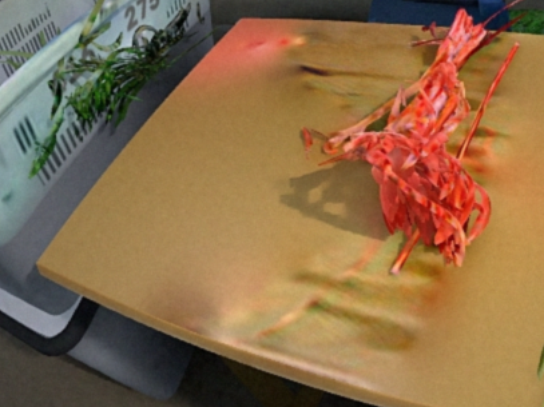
What's the straight distance from the spot at pixel (x=444, y=72) over to the spot at pixel (x=205, y=396)?
A. 79 centimeters B. 141 centimeters
Answer: A. 79 centimeters
Which one is more distant from the lens: the spot at pixel (x=471, y=52) or the spot at pixel (x=70, y=358)?
A. the spot at pixel (x=70, y=358) B. the spot at pixel (x=471, y=52)
Answer: A. the spot at pixel (x=70, y=358)
what depth is the spot at pixel (x=128, y=392) at
A. 39 centimeters B. 102 centimeters C. 165 centimeters D. 63 centimeters
Answer: B. 102 centimeters
What is the direct line distance between the spot at pixel (x=420, y=84) and the spot at pixel (x=374, y=16)?
A. 65 centimeters B. 173 centimeters C. 106 centimeters D. 40 centimeters
Answer: A. 65 centimeters
the camera and the spot at pixel (x=420, y=84) more than 20 centimeters apart?
A. Yes B. No
Answer: A. Yes
